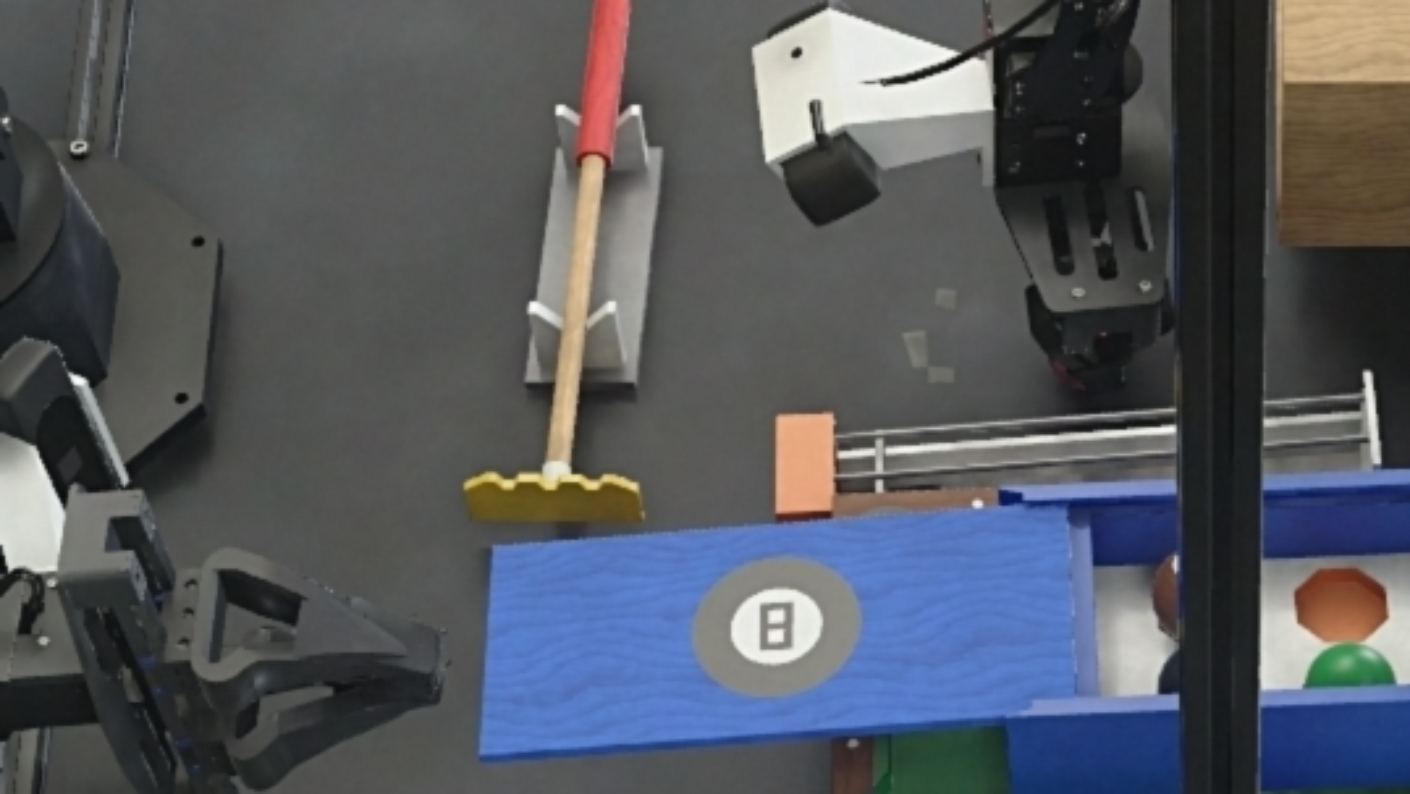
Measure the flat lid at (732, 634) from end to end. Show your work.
Actual span ≈ 19.3 cm
Opposite edges: (485, 653), (1071, 610)
Span in pixels = √((1071 − 485)² + (653 − 610)²) = 588 px
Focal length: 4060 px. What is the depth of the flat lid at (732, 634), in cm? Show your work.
Distance from the camera = focal length × actual span / span in pixels = 4060 × 19.3 / 588 = 133.3 cm
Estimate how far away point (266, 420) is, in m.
1.608
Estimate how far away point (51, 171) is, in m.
1.568
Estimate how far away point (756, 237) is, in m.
1.650
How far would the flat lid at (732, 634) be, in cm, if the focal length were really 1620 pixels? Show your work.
Distance from the camera = focal length × actual span / span in pixels = 1620 × 19.3 / 588 = 53.2 cm
